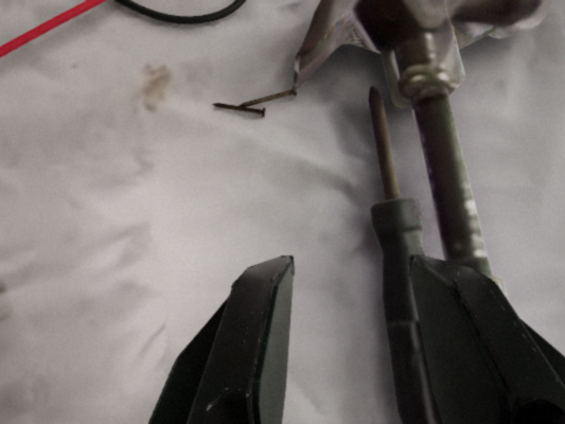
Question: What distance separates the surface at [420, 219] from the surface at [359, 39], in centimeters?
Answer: roughly 8.3 centimeters

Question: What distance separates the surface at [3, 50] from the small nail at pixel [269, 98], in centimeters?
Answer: roughly 10.7 centimeters

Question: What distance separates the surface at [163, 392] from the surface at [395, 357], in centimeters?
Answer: roughly 9.8 centimeters

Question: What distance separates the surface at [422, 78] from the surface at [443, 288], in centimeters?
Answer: roughly 10.3 centimeters

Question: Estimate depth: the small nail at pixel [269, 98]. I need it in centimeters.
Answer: roughly 17.1 centimeters

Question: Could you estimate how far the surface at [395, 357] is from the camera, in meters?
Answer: roughly 0.136 meters

